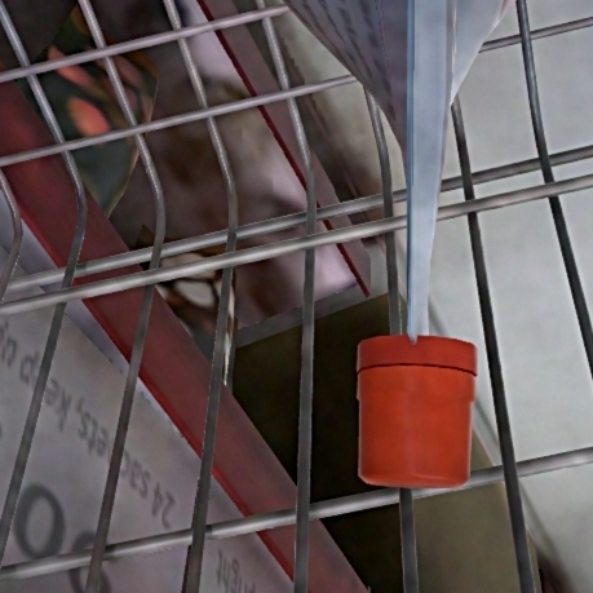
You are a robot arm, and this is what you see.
Find the depth of the point at (566, 539).
The scene depth at the point at (566, 539) is 114.9 cm.
Find the depth of the point at (591, 558).
The scene depth at the point at (591, 558) is 116.4 cm.
Find the depth of the point at (140, 119).
The scene depth at the point at (140, 119) is 64.9 cm.
Find the depth of the point at (332, 357).
The scene depth at the point at (332, 357) is 94.0 cm.
